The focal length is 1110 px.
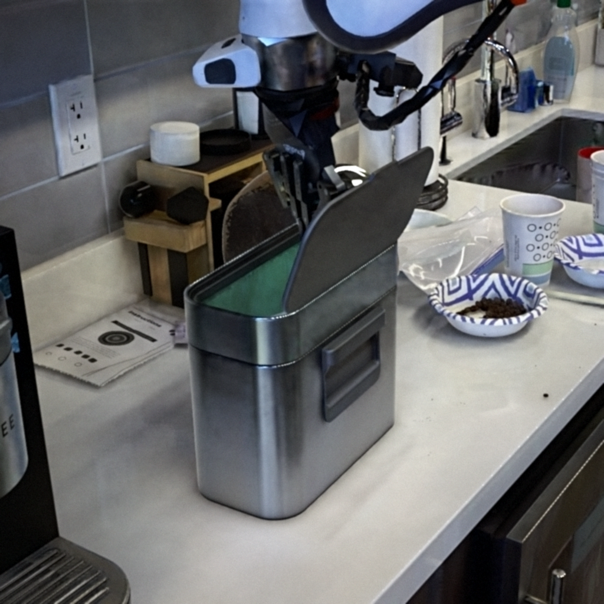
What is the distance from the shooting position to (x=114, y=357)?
1.357 m

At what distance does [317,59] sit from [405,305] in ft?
1.914

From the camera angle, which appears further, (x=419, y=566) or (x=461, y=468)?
(x=461, y=468)

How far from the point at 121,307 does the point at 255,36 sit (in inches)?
24.55

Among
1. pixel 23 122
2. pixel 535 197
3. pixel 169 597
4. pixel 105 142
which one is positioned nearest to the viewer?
pixel 169 597

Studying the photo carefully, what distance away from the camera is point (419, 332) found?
4.629 ft

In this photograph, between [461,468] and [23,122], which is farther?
[23,122]

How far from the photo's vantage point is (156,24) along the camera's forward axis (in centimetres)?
146.3

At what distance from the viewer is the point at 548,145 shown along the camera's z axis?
7.841ft

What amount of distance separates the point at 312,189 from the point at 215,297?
14.0 cm

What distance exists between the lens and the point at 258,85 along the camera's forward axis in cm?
97.6

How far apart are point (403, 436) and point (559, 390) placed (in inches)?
8.17

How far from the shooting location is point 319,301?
1.002m

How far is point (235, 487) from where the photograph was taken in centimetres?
105.6

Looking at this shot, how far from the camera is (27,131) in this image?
1.320 m

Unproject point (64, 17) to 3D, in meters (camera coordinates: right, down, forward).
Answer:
(-0.285, -0.341, 1.329)

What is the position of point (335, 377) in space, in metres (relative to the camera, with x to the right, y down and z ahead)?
(0.032, 0.072, 1.067)
